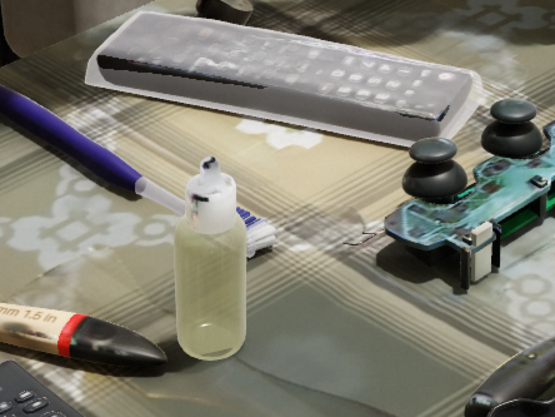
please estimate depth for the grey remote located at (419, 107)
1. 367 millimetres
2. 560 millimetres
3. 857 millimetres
3
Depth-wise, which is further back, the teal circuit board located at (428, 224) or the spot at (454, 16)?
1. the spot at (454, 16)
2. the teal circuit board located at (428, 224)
1
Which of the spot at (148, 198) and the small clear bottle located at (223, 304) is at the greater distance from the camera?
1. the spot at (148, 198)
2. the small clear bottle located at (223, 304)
1
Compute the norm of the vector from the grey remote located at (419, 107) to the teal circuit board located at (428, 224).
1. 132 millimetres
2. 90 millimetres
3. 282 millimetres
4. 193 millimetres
2
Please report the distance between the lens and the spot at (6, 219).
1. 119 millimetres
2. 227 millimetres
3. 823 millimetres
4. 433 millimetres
3
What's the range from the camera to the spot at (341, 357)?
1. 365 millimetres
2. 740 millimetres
2
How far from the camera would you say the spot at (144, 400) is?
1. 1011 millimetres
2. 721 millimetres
2
